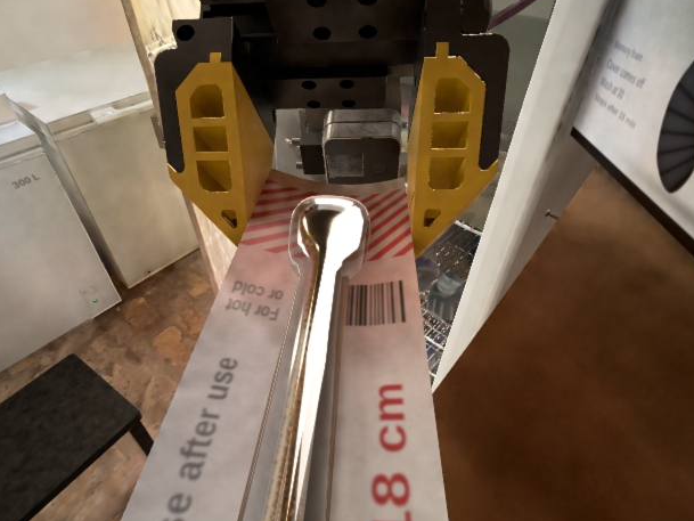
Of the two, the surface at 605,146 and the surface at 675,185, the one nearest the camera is the surface at 675,185.
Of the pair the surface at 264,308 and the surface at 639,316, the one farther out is the surface at 639,316.
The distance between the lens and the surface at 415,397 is 8.9 centimetres.
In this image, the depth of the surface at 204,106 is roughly 14.1 centimetres.
